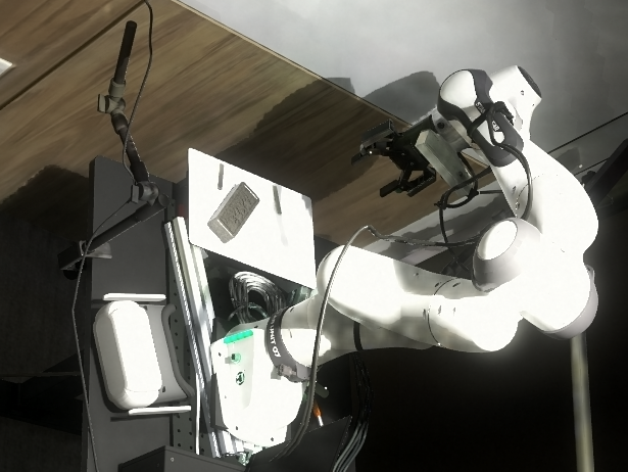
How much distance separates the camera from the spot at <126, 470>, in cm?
261
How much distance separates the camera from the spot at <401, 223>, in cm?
362
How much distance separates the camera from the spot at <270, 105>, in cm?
323
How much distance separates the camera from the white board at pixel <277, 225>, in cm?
303
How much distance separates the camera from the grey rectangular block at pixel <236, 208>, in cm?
293
